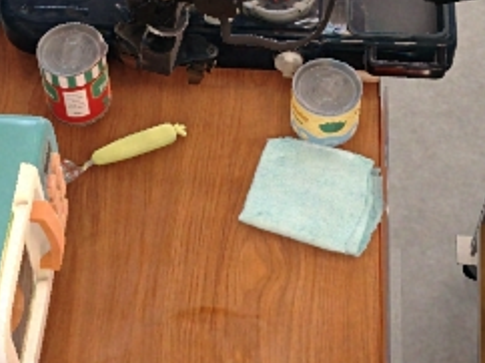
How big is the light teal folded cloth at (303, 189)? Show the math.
True size ~ 12.2 cm
Endpoints: (254, 174), (380, 214)
Size in the image = sqrt((380 - 254)**2 + (214 - 174)**2) = 132 px
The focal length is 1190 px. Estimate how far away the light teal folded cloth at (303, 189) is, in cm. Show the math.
Depth = focal length * true size / size in the image = 1190 * 12.2 / 132 = 110.0 cm
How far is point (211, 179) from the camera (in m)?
1.15
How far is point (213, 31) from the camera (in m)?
1.20
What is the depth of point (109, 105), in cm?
120.9
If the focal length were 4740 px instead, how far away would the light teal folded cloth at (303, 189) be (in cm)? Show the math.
Depth = focal length * true size / size in the image = 4740 * 12.2 / 132 = 438.1 cm
